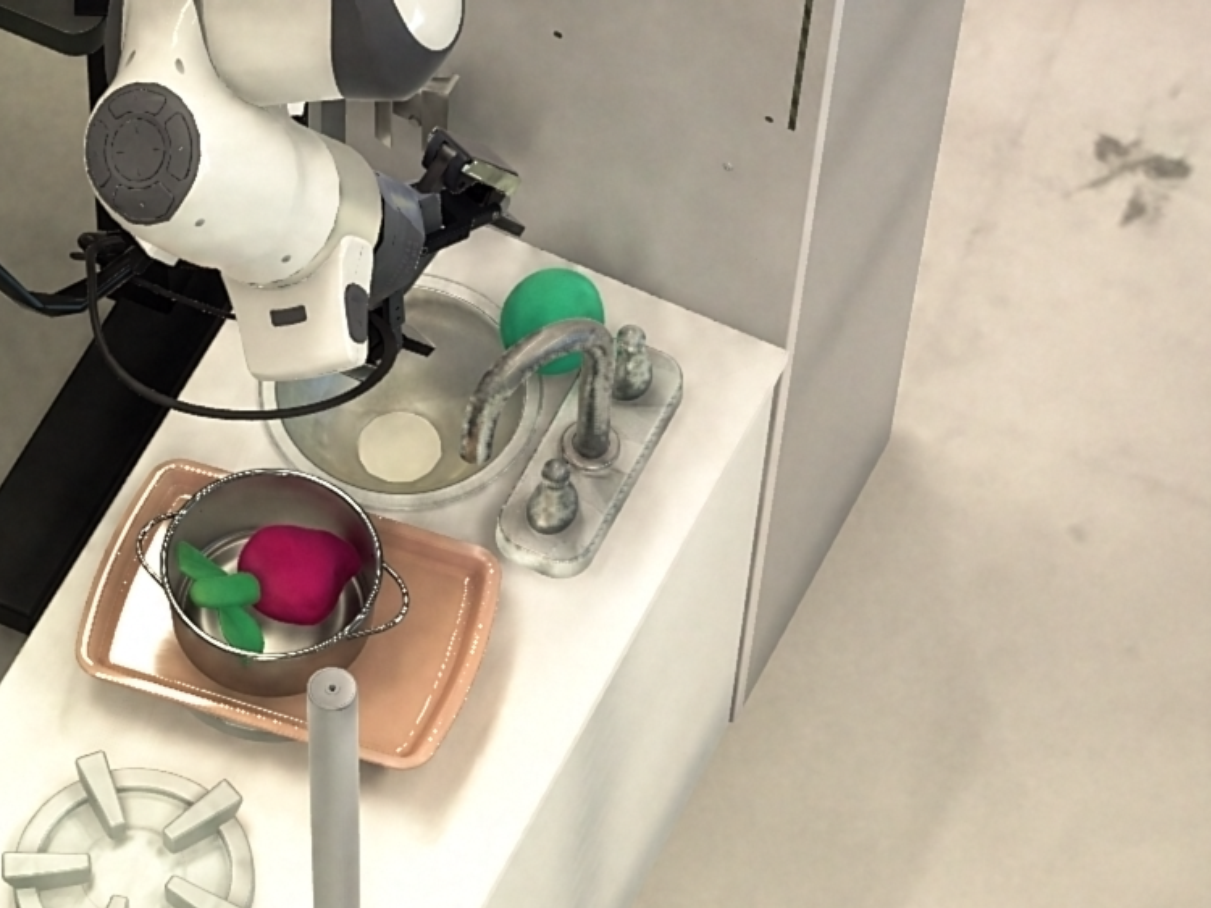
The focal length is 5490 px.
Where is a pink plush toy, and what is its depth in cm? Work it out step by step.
Pixel: (304, 577)
Edges: (261, 525), (279, 623)
Apparent span = sqrt((279 - 261)^2 + (623 - 525)^2) = 100 px
True span: about 5.7 cm
Depth = focal length * true span / apparent span = 5490 * 5.7 / 100 = 312.9 cm
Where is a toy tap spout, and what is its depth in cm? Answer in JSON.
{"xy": [533, 359], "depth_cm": 299.7}
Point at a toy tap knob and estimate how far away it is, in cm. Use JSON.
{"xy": [559, 504], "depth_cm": 308.8}
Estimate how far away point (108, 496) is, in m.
3.620
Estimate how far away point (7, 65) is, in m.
3.838
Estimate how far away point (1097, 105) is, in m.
3.829
